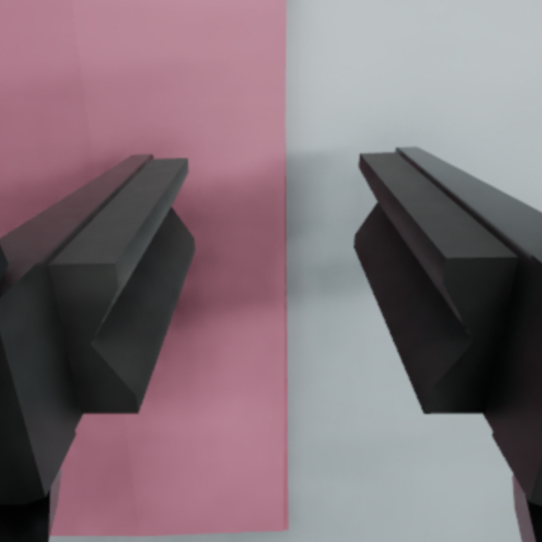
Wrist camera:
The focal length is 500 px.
Operator: Where do I need to move, side to side and up and down, to be pointing at the spot at column 282, row 347, in cm? Return JSON. Count right and down as positive.
Robot: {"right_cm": 0.4, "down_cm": 5.3}
Operator: How much should the claw move across and up or down to aim at the spot at column 298, row 91, in cm? Return JSON. Positive means right and down.
Robot: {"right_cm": 0.7, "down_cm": -2.0}
Operator: How far does the camera sit from the spot at column 298, row 91, in cm? Return JSON.
Robot: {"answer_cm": 13.3}
Operator: how far forward along the tool axis is the spot at column 282, row 347 relative to the finger tips
Report lengths in cm. Return JSON.
Robot: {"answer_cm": 2.5}
